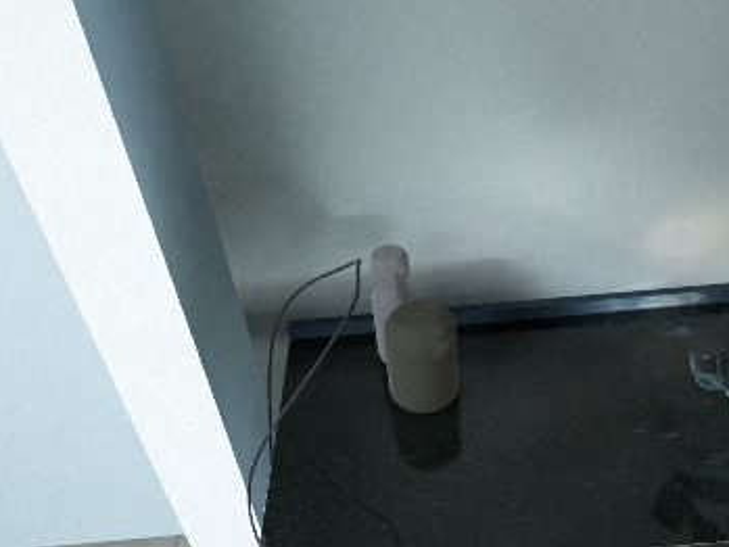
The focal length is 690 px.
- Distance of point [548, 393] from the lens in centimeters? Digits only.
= 126.3
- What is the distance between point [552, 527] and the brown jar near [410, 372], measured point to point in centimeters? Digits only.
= 35.2
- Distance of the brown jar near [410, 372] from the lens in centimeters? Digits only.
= 120.4
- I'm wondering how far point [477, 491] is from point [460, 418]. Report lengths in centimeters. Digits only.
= 16.7
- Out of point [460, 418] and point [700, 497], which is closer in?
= point [700, 497]
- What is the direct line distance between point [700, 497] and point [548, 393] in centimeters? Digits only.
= 32.6
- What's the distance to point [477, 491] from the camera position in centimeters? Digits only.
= 110.1
